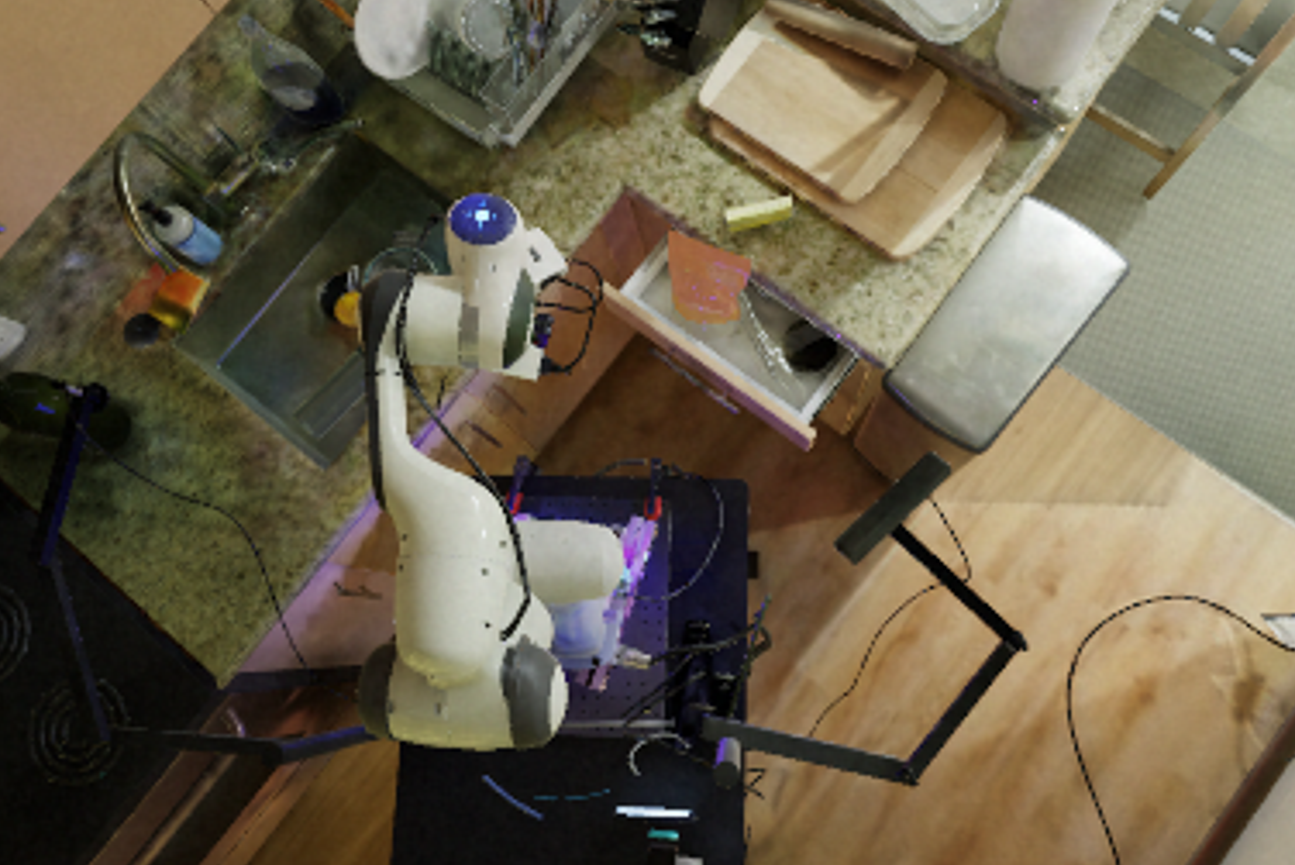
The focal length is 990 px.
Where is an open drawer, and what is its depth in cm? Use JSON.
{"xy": [656, 287], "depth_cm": 185.6}
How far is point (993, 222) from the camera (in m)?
1.683
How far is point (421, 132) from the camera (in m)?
1.830
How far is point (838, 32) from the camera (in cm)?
170.2
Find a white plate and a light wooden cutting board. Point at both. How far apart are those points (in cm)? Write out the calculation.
White plate: pixel (387, 49), depth ≈ 173.5 cm
Light wooden cutting board: pixel (862, 125), depth ≈ 170.4 cm
Gap across the image ≈ 83.5 cm
Depth gap = 173.5 - 170.4 = 3.1 cm
Distance = sqrt(gap across the image^2 + depth gap^2) = sqrt(83.5^2 + 3.1^2) = 83.6 cm
